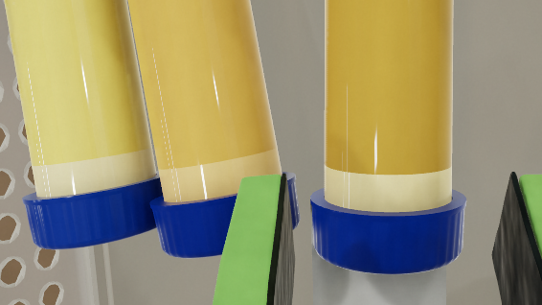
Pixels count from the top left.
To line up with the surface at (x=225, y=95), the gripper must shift left.
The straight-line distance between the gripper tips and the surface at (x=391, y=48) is 33 millimeters.
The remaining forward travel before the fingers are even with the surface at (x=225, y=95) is 32 millimeters.
